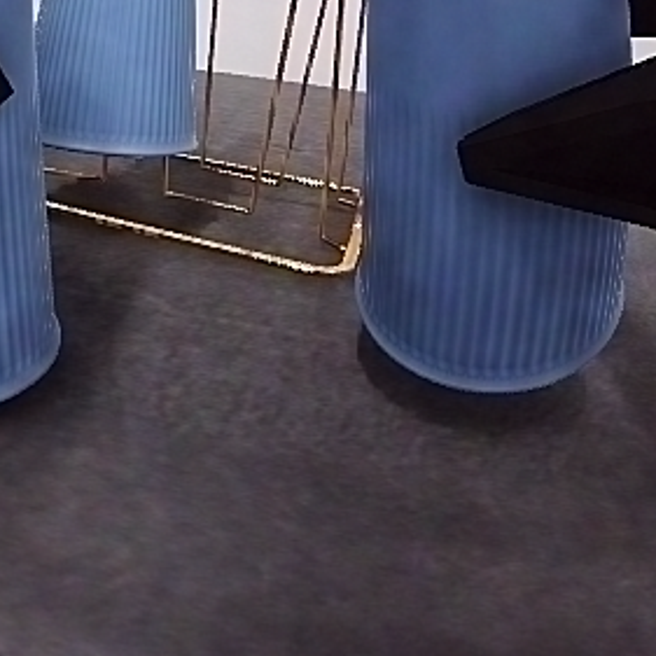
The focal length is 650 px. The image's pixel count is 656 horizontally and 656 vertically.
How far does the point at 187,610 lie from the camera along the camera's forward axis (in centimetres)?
12.0

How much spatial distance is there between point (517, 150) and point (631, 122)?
2.3 cm

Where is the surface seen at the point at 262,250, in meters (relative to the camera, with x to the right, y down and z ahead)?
(-0.029, -0.034, 0.284)

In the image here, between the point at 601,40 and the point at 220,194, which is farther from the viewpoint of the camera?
the point at 220,194

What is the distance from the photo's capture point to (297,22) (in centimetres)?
75.1

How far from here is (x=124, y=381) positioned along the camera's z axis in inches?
7.12

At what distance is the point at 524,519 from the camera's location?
0.161 meters

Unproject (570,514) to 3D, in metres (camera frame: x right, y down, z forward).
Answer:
(0.067, 0.052, 0.165)

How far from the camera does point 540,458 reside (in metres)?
0.185

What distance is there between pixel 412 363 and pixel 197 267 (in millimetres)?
116

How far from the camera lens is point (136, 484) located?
0.482ft

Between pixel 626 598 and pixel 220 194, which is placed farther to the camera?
pixel 220 194

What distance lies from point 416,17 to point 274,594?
0.387 ft

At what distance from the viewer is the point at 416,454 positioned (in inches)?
7.05

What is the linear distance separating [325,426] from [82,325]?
0.086 meters

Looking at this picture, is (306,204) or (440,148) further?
(306,204)

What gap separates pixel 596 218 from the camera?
13.8 cm
